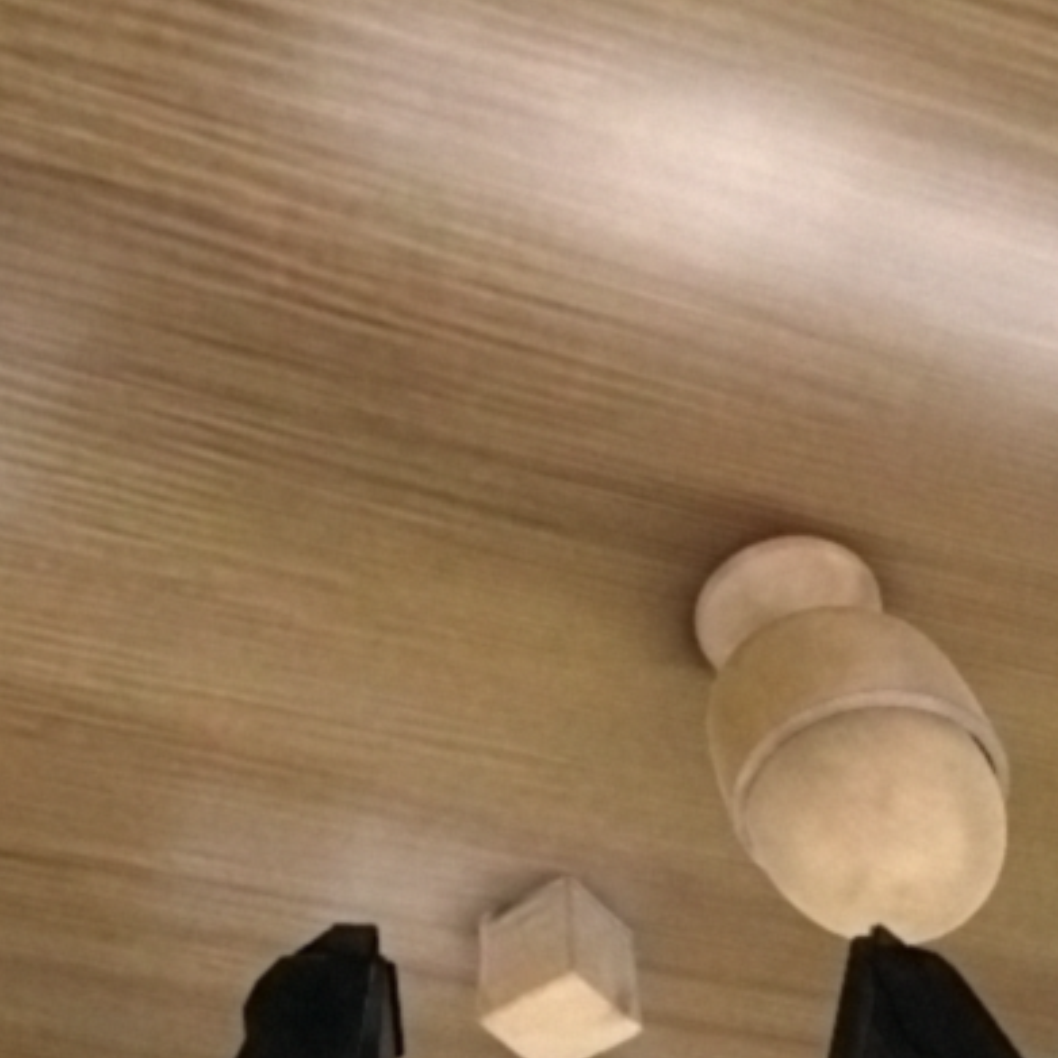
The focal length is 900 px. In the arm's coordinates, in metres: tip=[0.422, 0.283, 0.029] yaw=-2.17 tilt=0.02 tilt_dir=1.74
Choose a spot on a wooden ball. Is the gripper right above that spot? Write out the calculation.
Wooden ball: at (929, 810)
Going straight down, the gripper lands at: (576, 535)
Offset right in the picture ≈ 0.051 m
Offset up in the picture ≈ -0.005 m
Picture right, in the arm's axes = (cos(yaw), sin(yaw)) = (cos(-2.17), sin(-2.17)) = (-0.564, -0.826)
Picture up, in the arm's axes = (-sin(yaw), cos(yaw)) = (0.826, -0.564)
Move = offset right × picture right + offset up × picture up = 0.051 × (-0.564, -0.826) + (-0.005) × (0.826, -0.564) = (-0.033, -0.039) m
New position = tip + move = (0.422, 0.283) + (-0.033, -0.039) = (0.389, 0.244) m
Length of the move = √((-0.033)² + (-0.039)²) = 0.051 m
Lined up (within 0.02 m)? 0.051 ≥ 0.02, so no
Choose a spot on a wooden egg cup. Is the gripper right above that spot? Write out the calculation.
Wooden egg cup: at (805, 658)
Going straight down, the gripper lands at: (576, 535)
Offset right in the picture ≈ 0.038 m
Offset up in the picture ≈ 0.002 m
Picture right, in the arm's axes = (cos(yaw), sin(yaw)) = (cos(-2.17), sin(-2.17)) = (-0.564, -0.826)
Picture up, in the arm's axes = (-sin(yaw), cos(yaw)) = (0.826, -0.564)
Move = offset right × picture right + offset up × picture up = 0.038 × (-0.564, -0.826) + 0.002 × (0.826, -0.564) = (-0.020, -0.033) m
New position = tip + move = (0.422, 0.283) + (-0.020, -0.033) = (0.402, 0.250) m
Length of the move = √((-0.020)² + (-0.033)²) = 0.039 m
Lined up (within 0.02 m)? 0.039 ≥ 0.02, so no
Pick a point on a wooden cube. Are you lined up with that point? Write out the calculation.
Wooden cube: at (550, 967)
Going straight down, the gripper lands at: (576, 535)
Offset right in the picture ≈ -0.005 m
Offset up in the picture ≈ -0.109 m
Picture right, in the arm's axes = (cos(yaw), sin(yaw)) = (cos(-2.17), sin(-2.17)) = (-0.564, -0.826)
Picture up, in the arm's axes = (-sin(yaw), cos(yaw)) = (0.826, -0.564)
Move = offset right × picture right + offset up × picture up = -0.005 × (-0.564, -0.826) + (-0.109) × (0.826, -0.564) = (-0.087, 0.066) m
New position = tip + move = (0.422, 0.283) + (-0.087, 0.066) = (0.335, 0.349) m
Length of the move = √((-0.087)² + 0.066²) = 0.109 m
Lined up (within 0.02 m)? 0.109 ≥ 0.02, so no
